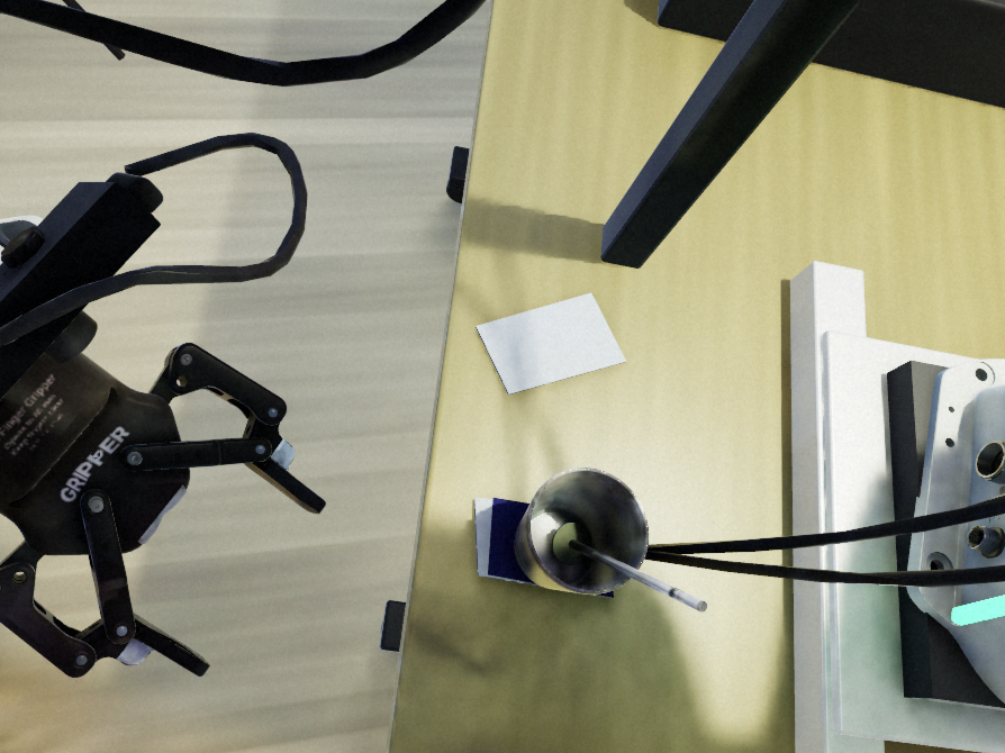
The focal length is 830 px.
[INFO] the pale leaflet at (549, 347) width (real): 2 in.
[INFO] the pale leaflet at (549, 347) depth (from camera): 21 in.
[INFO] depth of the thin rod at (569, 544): 19 in.
